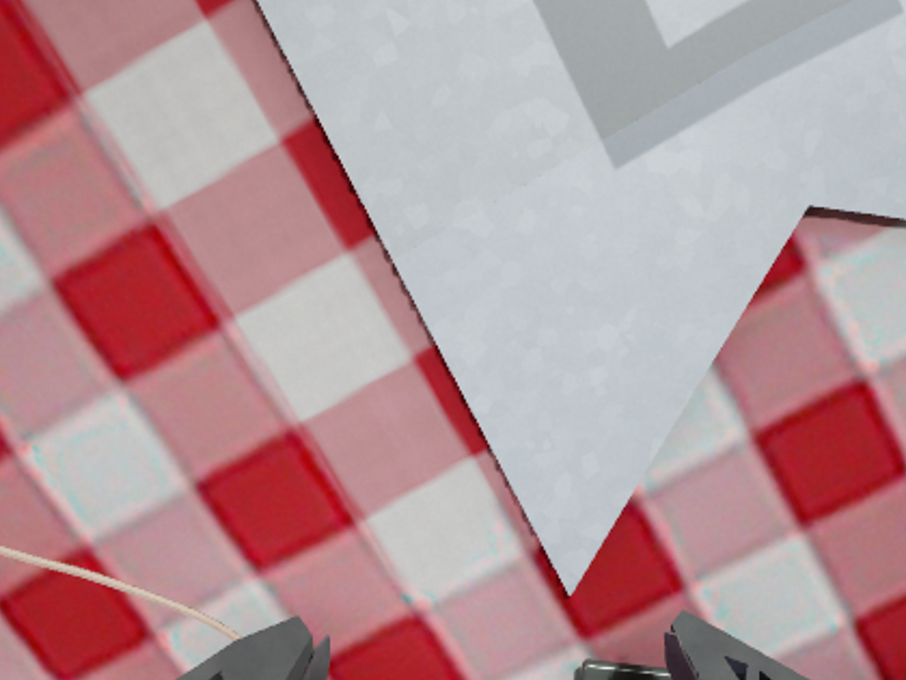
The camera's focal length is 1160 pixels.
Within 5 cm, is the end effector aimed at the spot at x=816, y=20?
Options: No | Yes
No
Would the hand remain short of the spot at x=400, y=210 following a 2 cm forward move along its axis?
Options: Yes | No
Yes
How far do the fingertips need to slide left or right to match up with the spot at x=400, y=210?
1.4 cm to the left.
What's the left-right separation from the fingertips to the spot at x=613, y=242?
1.7 cm to the right.
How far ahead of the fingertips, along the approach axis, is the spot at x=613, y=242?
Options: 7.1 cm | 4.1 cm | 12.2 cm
4.1 cm
